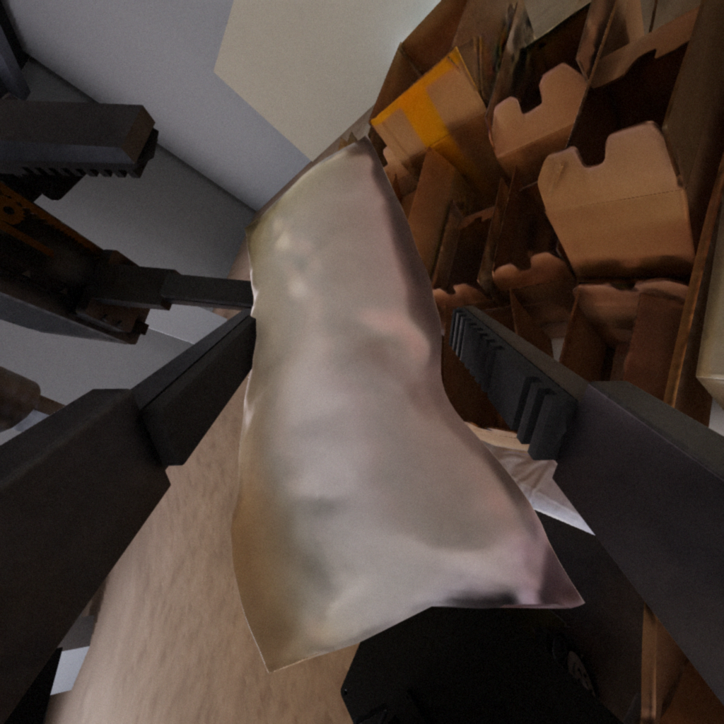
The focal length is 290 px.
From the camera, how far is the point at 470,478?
2.39 inches

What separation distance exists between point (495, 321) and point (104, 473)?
8.5cm

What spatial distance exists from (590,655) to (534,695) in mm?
342

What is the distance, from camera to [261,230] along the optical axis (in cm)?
9.9

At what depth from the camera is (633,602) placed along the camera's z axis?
2.300 feet

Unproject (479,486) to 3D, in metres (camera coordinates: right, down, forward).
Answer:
(0.024, 0.026, 0.060)

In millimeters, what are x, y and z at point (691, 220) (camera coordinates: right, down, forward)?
(241, -104, 213)

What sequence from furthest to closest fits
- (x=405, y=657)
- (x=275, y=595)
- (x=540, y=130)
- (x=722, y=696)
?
(x=405, y=657) > (x=540, y=130) > (x=275, y=595) > (x=722, y=696)

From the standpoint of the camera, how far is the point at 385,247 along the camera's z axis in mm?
79

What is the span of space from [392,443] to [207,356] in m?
0.044

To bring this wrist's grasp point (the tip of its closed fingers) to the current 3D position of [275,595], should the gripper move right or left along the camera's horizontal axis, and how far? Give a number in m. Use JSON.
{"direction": "left", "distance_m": 0.017}

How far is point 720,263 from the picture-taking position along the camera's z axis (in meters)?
0.193

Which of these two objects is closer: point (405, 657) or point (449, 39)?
point (449, 39)

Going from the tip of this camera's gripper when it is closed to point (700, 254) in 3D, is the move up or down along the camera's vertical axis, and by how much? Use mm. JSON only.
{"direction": "up", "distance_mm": 60}

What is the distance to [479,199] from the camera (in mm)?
602

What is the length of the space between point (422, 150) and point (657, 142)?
0.436 m

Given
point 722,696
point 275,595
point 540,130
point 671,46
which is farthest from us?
point 540,130

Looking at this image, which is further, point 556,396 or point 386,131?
point 386,131

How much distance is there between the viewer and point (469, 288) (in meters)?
0.409

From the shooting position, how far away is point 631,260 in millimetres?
270

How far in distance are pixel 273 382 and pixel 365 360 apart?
23 mm

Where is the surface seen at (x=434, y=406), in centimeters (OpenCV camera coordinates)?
(1.7, 1.1, 6.9)

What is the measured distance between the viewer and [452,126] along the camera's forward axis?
0.474m

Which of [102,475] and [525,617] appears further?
[525,617]

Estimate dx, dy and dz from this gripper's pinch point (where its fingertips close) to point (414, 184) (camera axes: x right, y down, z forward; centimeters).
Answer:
(11.8, -38.5, 55.5)

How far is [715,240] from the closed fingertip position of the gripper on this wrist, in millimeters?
304

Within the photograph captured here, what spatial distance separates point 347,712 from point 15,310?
1.699 meters
